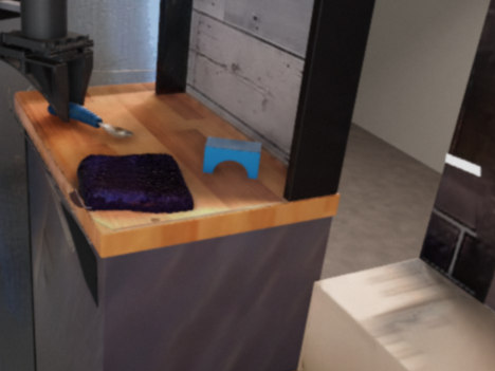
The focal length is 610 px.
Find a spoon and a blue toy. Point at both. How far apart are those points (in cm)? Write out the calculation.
Spoon: pixel (83, 116), depth ~ 75.3 cm
Blue toy: pixel (217, 148), depth ~ 64.5 cm
Difference across the image ~ 16.1 cm
Depth difference = 75.3 - 64.5 = 10.8 cm
Distance = sqrt(difference across the image**2 + depth difference**2) = sqrt(16.1**2 + 10.8**2) = 19.4 cm
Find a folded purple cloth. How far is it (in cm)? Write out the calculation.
Pixel: (151, 180)
Edges: (79, 183), (185, 183)
Span in the image = 185 - 79 = 106 px
True span ~ 10.5 cm
Distance from the camera = focal length * true span / span in the image = 610 * 10.5 / 106 = 60.4 cm
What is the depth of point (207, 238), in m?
0.586
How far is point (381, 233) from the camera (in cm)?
204.7
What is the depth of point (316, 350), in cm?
68.1
